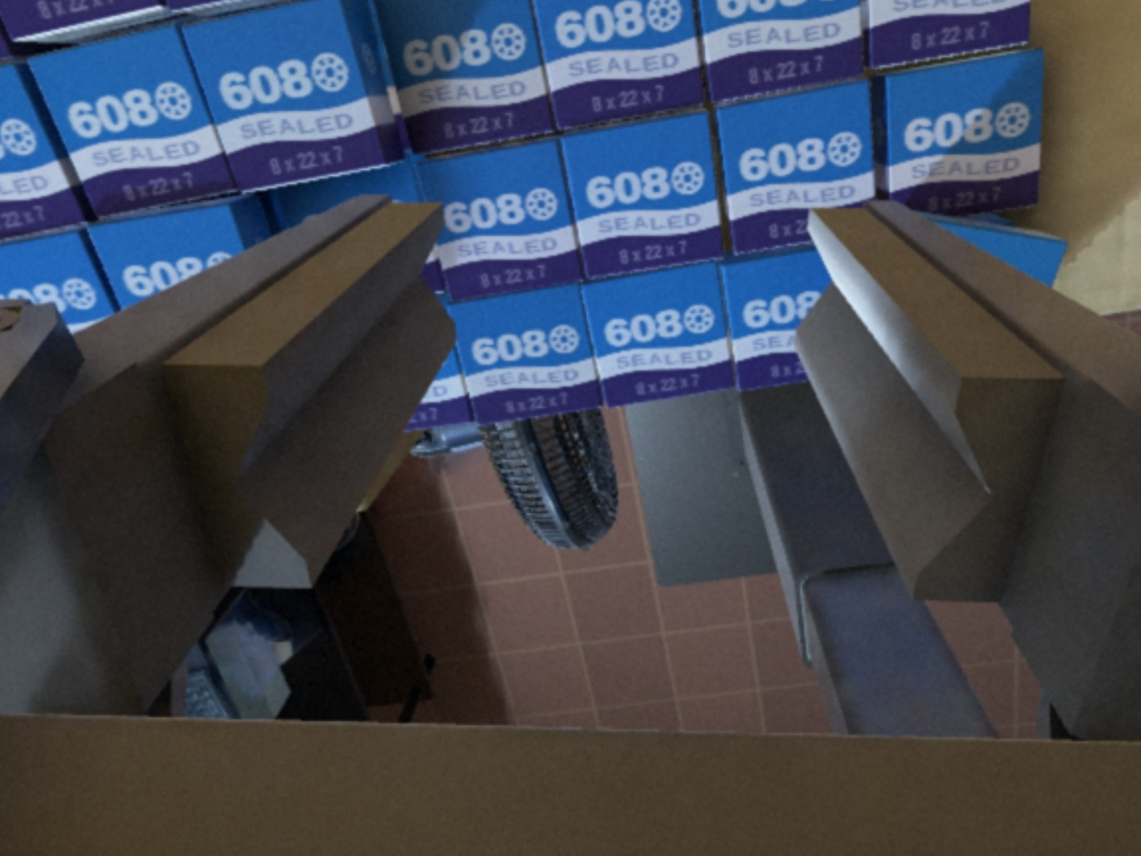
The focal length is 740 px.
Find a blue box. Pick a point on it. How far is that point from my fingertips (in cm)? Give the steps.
Where the fingertips would meet: pixel (625, 270), depth ≈ 11.2 cm
Blue box: pixel (276, 119), depth ≈ 16.5 cm
Forward = object depth - fingertip depth = 16.5 - 11.2 = 5.3 cm
Right of the fingertips ≈ -7.7 cm
Down from the fingertips ≈ -4.1 cm
Distance = sqrt(forward^2 + right^2 + down^2) = sqrt(5.3^2 + (-7.7)^2 + (-4.1)^2) = 10.2 cm
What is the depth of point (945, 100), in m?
0.173
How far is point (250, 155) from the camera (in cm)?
16.8
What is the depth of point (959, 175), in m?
0.179
